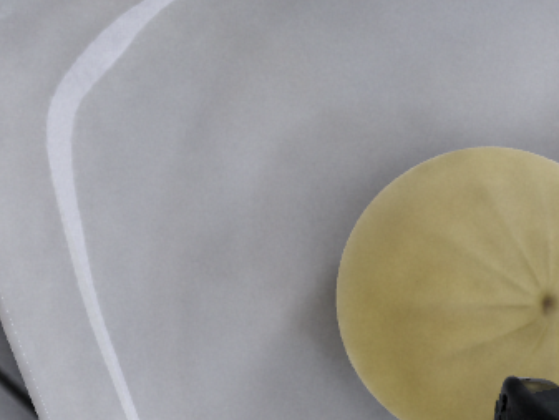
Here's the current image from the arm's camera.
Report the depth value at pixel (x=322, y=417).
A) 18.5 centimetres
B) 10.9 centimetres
A

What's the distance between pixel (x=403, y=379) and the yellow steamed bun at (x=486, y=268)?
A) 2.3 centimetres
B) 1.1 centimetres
A

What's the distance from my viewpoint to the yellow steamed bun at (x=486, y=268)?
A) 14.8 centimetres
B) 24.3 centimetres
A

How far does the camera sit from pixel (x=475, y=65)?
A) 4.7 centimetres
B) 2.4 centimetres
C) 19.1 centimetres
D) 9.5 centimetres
C

